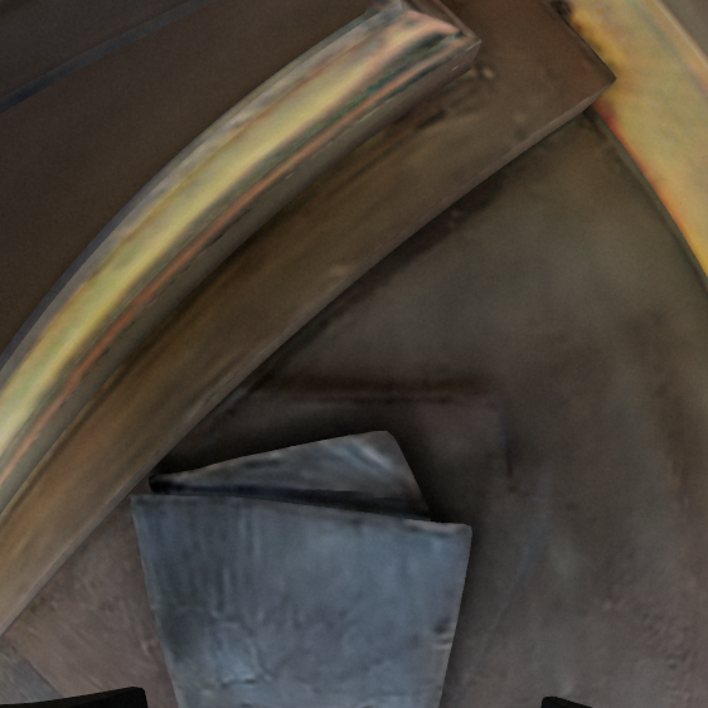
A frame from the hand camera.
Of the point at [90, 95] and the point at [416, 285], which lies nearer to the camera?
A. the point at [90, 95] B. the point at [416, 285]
A. the point at [90, 95]
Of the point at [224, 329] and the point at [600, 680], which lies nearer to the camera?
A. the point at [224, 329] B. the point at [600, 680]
A. the point at [224, 329]
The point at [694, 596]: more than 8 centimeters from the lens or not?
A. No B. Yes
B. Yes
